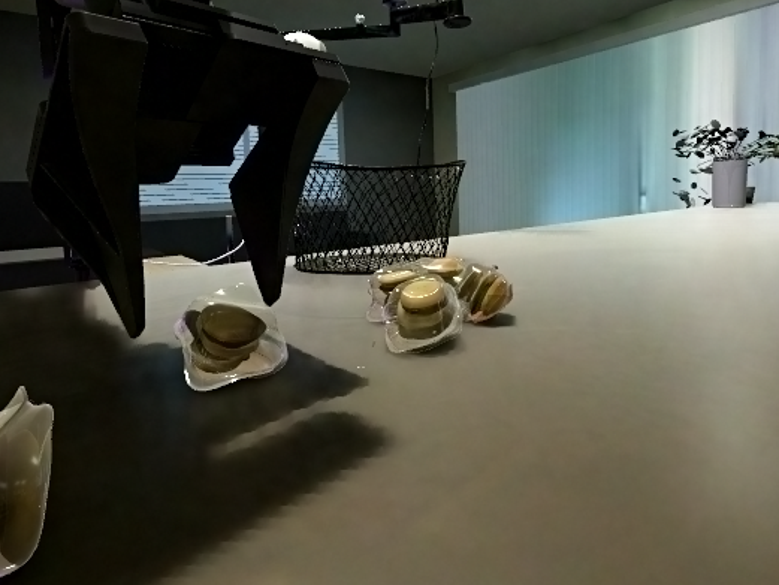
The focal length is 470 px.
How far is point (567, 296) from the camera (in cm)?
32.8
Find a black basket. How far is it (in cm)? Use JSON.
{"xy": [319, 270], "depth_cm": 45.0}
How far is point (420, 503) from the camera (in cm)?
11.7
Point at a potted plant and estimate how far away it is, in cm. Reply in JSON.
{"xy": [778, 153], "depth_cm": 123.3}
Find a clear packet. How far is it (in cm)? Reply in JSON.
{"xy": [248, 335], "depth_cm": 20.0}
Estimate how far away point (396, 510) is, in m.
0.114
